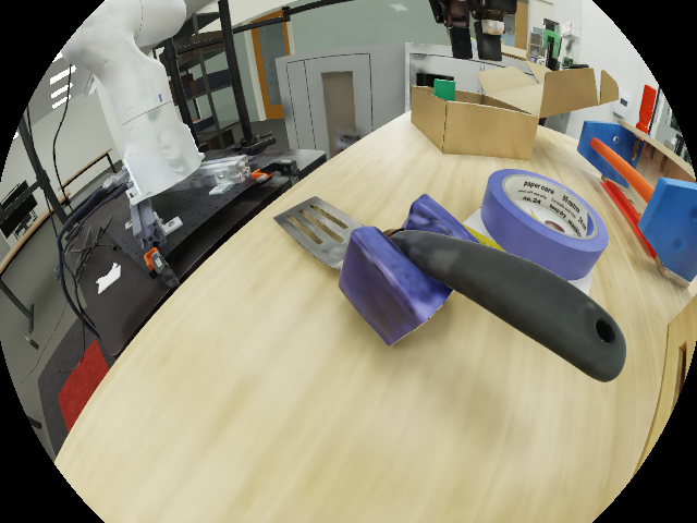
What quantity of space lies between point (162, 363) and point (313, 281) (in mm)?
108

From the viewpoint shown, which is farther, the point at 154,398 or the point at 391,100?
the point at 391,100

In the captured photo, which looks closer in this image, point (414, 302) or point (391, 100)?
point (414, 302)

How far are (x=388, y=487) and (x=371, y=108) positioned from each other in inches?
59.71

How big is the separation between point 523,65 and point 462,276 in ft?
4.270

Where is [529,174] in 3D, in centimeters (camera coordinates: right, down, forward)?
(15.1, -7.2, 15.7)

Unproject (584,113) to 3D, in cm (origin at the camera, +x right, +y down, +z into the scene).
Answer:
(106.8, -66.9, 59.5)

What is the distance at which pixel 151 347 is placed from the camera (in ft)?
0.378

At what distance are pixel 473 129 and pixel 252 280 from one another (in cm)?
29.7

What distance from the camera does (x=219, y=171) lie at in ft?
1.352

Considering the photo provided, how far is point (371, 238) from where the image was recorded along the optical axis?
3.54 inches

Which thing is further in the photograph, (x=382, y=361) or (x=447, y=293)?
(x=382, y=361)

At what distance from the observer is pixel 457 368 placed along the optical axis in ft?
0.329

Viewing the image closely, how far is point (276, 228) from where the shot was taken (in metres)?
0.188

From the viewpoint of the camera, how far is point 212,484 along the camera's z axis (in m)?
0.065

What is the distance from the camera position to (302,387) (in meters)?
0.101

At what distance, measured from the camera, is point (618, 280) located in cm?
11.5
